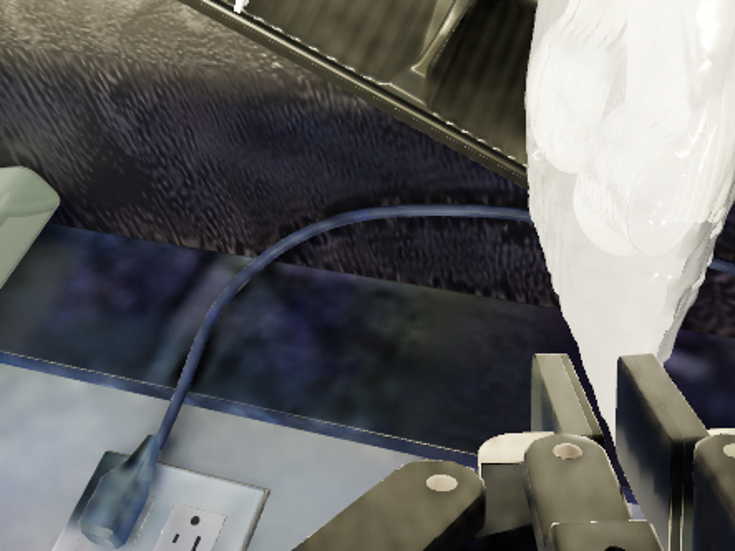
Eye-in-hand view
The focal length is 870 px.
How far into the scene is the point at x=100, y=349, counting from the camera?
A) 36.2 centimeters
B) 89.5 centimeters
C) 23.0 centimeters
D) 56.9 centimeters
D) 56.9 centimeters

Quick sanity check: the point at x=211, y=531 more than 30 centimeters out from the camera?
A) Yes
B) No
A) Yes

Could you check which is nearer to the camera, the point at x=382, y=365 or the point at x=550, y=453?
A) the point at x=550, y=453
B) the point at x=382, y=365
A) the point at x=550, y=453

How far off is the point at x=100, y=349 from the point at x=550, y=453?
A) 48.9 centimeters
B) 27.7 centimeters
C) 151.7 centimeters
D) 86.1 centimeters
A) 48.9 centimeters

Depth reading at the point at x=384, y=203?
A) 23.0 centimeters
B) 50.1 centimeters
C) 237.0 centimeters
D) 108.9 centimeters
B) 50.1 centimeters

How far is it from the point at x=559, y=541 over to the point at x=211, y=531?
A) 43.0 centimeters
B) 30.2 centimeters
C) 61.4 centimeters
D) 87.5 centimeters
A) 43.0 centimeters

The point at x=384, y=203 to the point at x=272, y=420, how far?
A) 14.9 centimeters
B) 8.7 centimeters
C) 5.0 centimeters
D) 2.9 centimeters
A) 14.9 centimeters

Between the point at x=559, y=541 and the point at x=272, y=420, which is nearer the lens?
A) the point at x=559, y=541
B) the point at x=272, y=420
A) the point at x=559, y=541

